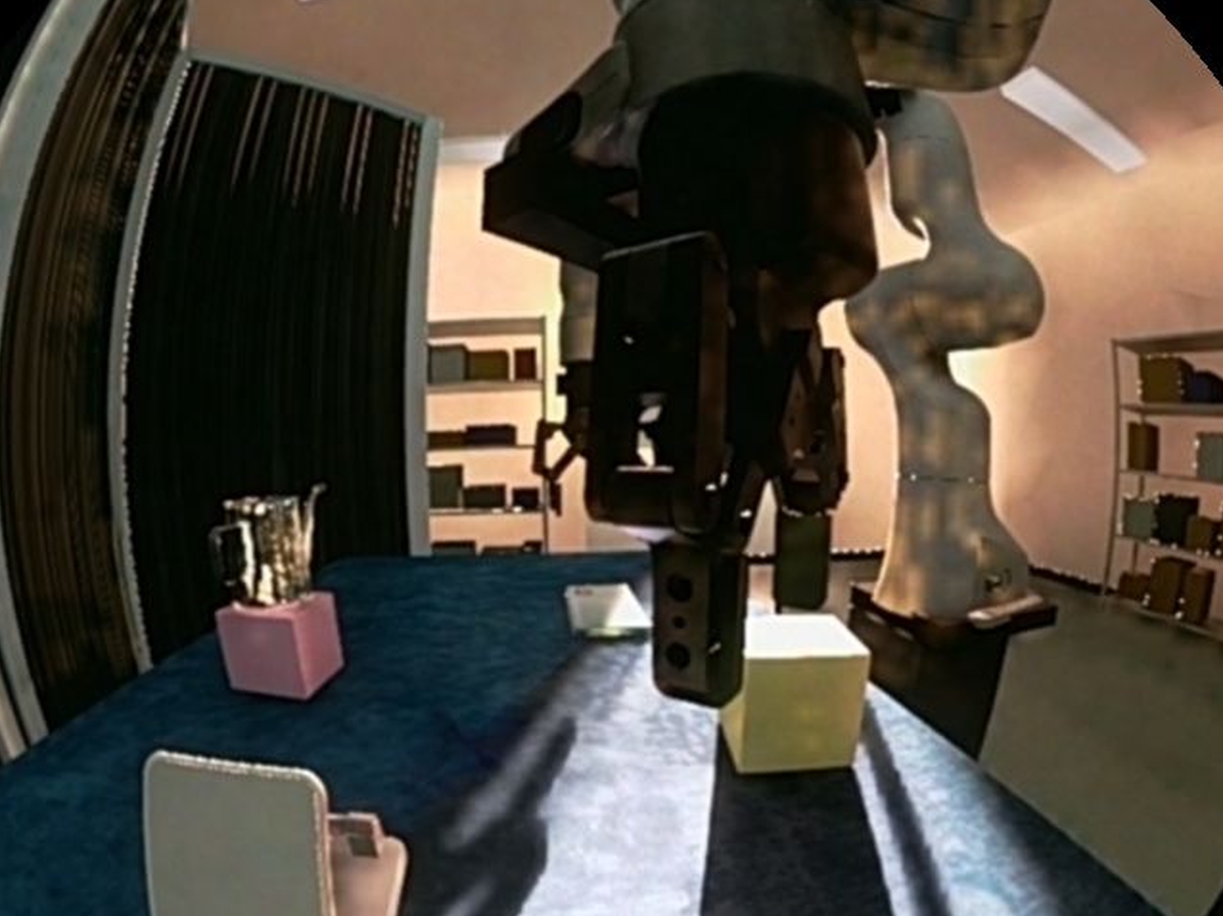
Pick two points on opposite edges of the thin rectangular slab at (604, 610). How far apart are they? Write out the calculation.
Real size ≈ 7.5 cm
Edges: (569, 612), (639, 609)
Apparent size = √((639 − 569)² + (612 − 609)²) = 70 px
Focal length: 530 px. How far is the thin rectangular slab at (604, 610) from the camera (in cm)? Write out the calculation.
Depth = focal length × real size ÷ apparent size = 530 × 7.5 ÷ 70 = 56.8 cm
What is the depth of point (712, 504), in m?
0.092
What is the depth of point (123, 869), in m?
0.139
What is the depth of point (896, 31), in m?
0.105
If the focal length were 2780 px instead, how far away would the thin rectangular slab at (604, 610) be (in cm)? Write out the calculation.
Depth = focal length × real size ÷ apparent size = 2780 × 7.5 ÷ 70 = 297.9 cm
